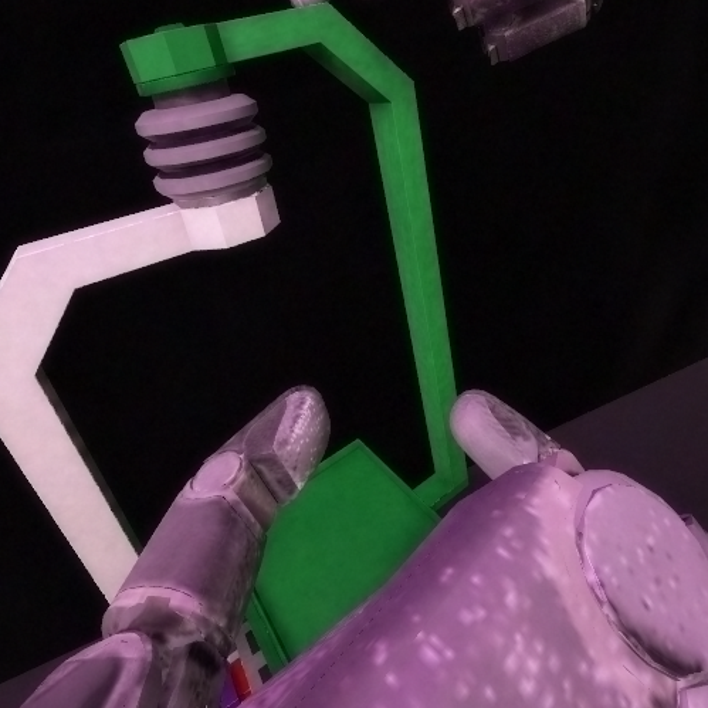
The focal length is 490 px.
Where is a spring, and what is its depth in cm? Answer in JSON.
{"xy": [190, 159], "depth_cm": 14.4}
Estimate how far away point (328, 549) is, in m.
0.274
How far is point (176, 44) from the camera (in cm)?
13.5
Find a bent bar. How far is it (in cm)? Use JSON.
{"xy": [43, 271], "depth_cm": 14.2}
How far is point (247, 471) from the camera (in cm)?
10.4
